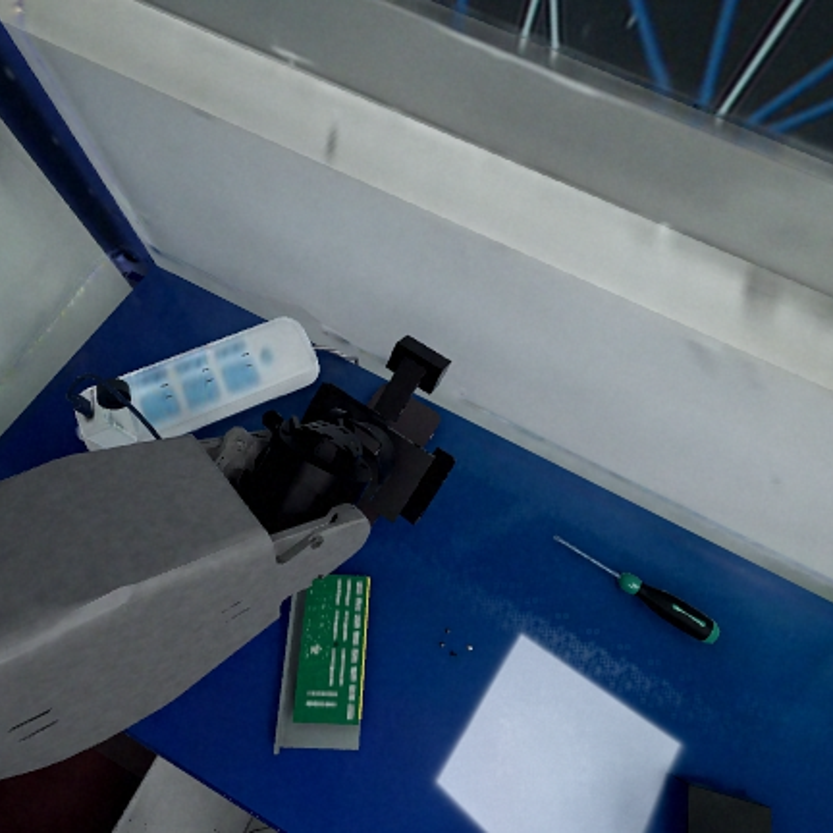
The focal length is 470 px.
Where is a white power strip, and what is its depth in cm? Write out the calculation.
Location: (282, 351)
Endpoints: (209, 343), (235, 414)
Apparent size = √((235 − 209)² + (414 − 343)²) = 76 px
Real size ≈ 8.0 cm
Distance = focal length × real size ÷ apparent size = 470 × 8.0 ÷ 76 = 49.5 cm
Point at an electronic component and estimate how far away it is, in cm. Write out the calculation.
Location: (303, 714)
Endpoints: (283, 662), (364, 667)
Apparent size = √((364 − 283)² + (667 − 662)²) = 81 px
Real size ≈ 7.0 cm
Distance = focal length × real size ÷ apparent size = 470 × 7.0 ÷ 81 = 40.6 cm
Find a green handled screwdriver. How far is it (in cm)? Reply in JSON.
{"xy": [706, 629], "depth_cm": 43.3}
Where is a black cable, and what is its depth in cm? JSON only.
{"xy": [110, 390], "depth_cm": 35.6}
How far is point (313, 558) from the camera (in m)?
0.23
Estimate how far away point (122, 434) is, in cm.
42.7
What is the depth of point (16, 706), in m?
0.16
